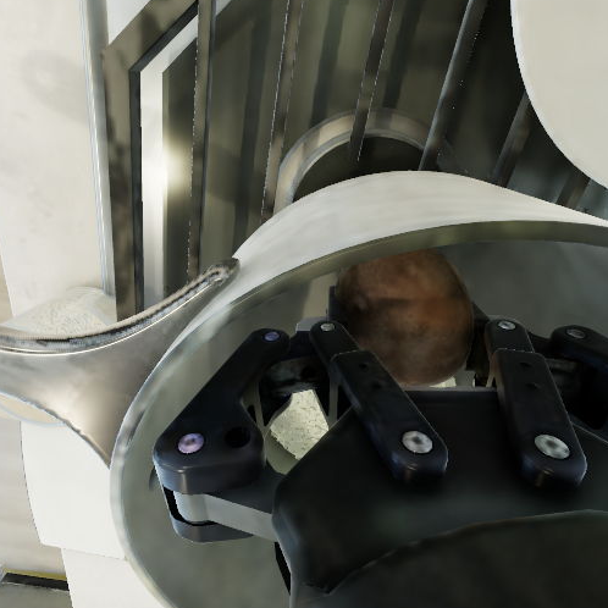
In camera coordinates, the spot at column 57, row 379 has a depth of 10 centimetres.
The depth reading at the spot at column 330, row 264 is 7 centimetres.
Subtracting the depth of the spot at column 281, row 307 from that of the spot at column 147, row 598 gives 23 centimetres.
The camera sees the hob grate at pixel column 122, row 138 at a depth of 17 centimetres.
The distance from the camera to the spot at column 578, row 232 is 7 centimetres.
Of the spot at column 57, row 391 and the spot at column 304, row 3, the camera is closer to the spot at column 57, row 391.
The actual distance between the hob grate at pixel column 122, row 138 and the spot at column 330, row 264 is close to 15 centimetres.
